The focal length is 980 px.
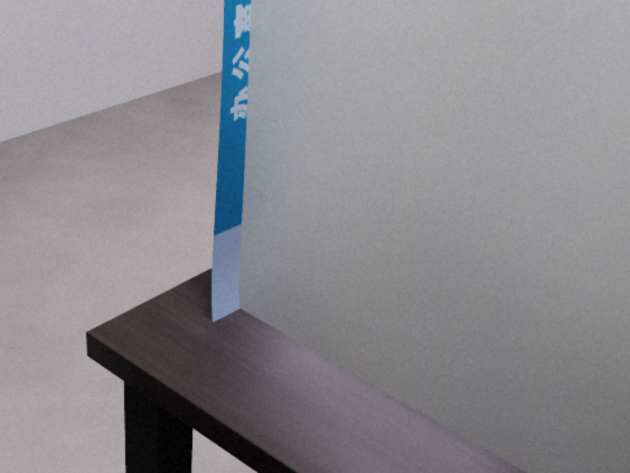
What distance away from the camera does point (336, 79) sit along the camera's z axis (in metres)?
0.661

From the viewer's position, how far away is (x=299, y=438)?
68.6 centimetres

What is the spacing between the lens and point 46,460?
5.470 ft

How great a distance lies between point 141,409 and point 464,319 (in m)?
0.290

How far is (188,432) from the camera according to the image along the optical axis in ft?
2.715

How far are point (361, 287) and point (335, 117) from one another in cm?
12.7

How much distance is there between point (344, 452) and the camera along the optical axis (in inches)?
26.69

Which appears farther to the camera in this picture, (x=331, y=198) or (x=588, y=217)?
(x=331, y=198)

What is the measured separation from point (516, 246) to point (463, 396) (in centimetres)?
13.2

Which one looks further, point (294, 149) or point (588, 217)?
point (294, 149)

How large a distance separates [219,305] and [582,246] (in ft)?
1.055

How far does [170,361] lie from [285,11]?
0.273 metres

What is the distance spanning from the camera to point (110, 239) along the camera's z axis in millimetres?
2280

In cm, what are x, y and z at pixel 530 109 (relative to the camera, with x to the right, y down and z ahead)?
(12.7, -7.5, 57.4)

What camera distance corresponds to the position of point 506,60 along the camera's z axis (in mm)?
573

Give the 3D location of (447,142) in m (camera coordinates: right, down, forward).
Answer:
(0.084, -0.059, 0.620)

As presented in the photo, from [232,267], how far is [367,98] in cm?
20.7

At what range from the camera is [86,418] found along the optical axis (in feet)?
5.784

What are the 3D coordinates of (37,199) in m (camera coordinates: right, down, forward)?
(-0.667, -0.087, 2.403)

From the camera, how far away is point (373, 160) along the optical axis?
66.5cm
